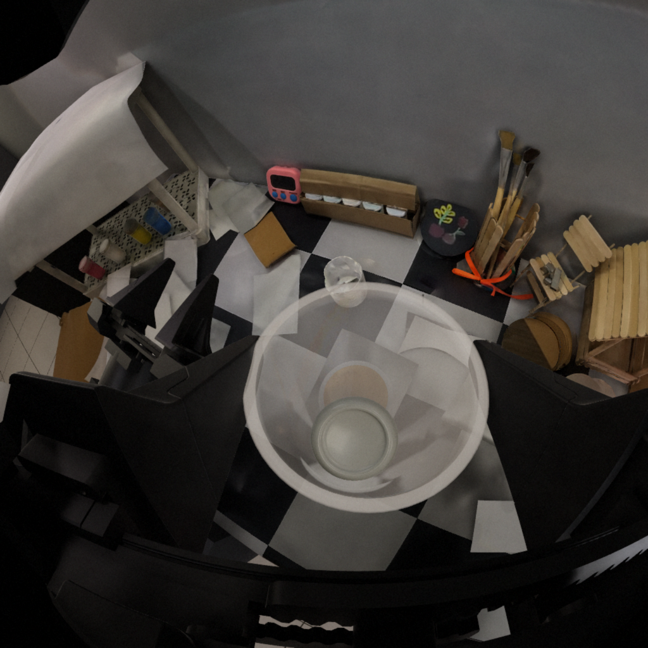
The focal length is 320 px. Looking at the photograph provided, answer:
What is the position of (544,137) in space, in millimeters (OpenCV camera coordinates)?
(208, -176, 221)

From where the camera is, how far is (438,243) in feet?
1.341

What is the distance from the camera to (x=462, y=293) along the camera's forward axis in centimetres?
39.2

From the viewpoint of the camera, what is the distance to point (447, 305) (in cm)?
39.3

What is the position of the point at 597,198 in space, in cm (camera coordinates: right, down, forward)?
(28.8, -13.2, 23.7)

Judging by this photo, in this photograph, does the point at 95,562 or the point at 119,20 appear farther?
the point at 119,20

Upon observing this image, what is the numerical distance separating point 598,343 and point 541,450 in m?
0.394

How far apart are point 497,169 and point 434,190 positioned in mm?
100

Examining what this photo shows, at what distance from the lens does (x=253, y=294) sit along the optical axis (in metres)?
0.471

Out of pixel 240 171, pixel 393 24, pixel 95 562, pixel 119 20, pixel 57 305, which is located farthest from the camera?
pixel 57 305

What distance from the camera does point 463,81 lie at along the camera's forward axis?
217mm

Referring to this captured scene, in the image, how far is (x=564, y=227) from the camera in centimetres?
30.5

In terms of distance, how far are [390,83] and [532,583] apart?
36.0 centimetres

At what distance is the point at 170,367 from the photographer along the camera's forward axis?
0.207 m

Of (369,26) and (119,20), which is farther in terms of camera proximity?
(119,20)

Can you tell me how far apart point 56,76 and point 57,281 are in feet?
2.606

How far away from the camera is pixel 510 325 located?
0.348m
